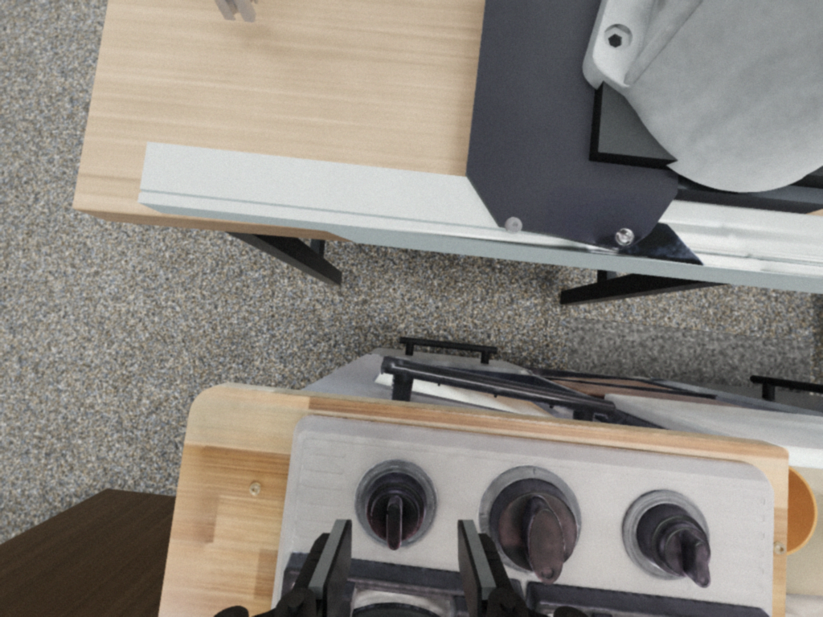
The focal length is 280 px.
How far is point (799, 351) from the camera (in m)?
0.706
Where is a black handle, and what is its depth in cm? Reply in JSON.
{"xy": [411, 341], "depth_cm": 57.5}
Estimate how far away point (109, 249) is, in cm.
73.5
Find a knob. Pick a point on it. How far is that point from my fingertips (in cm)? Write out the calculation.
Where the fingertips would meet: pixel (404, 545), depth: about 12.8 cm
Knob: pixel (384, 497), depth: about 15.4 cm
Forward = object depth - fingertip depth = 15.4 - 12.8 = 2.6 cm
Right of the fingertips: about -1.2 cm
Down from the fingertips: about -0.4 cm
Distance = sqrt(forward^2 + right^2 + down^2) = sqrt(2.6^2 + (-1.2)^2 + (-0.4)^2) = 2.9 cm
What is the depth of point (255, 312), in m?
0.721
